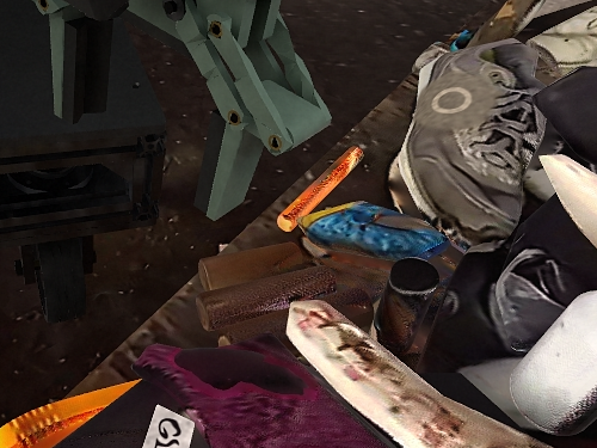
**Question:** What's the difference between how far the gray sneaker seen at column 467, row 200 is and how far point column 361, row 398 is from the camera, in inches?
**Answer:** About 7.6 inches.

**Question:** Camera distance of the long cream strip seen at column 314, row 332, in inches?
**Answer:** About 11.6 inches.

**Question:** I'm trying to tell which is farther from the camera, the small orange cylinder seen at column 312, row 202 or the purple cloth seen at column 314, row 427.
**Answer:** The small orange cylinder.

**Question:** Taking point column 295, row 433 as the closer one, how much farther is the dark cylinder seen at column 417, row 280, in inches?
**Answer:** About 4.7 inches.

